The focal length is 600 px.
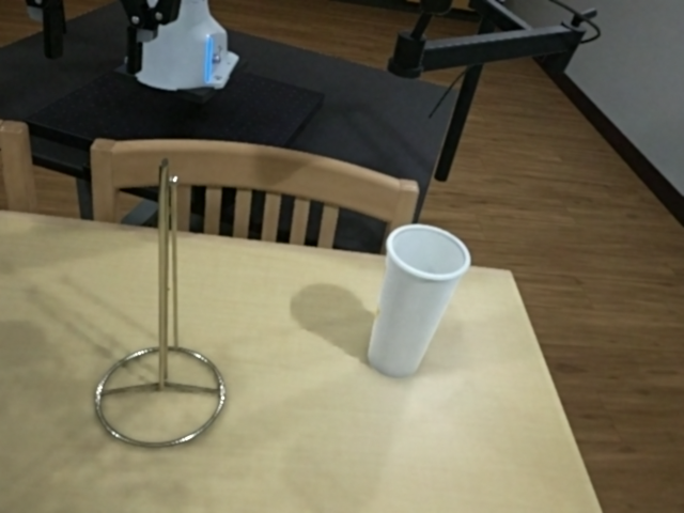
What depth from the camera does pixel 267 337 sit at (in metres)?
0.736

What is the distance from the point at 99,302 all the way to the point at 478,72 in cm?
72.2

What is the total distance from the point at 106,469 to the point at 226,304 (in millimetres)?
257

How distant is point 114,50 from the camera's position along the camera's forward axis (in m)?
1.405

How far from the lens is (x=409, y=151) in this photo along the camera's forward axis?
1.255m

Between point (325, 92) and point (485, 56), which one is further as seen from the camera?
point (325, 92)

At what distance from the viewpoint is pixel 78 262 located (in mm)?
783

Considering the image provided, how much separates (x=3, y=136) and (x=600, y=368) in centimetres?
172.6

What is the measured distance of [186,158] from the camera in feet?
2.814

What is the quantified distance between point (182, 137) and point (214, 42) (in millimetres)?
177

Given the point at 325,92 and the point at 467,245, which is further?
the point at 467,245

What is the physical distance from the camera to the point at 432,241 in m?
0.675

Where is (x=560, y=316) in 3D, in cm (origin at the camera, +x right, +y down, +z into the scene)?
(74.4, 20.6, 203.0)

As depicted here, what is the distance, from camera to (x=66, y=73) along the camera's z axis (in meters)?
1.273

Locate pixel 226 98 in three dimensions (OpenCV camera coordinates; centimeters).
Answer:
(-24.1, -32.8, 124.0)

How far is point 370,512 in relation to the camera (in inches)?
22.80

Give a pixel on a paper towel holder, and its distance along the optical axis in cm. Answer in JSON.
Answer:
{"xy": [162, 227], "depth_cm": 51.6}

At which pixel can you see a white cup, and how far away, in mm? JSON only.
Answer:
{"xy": [422, 296], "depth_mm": 623}
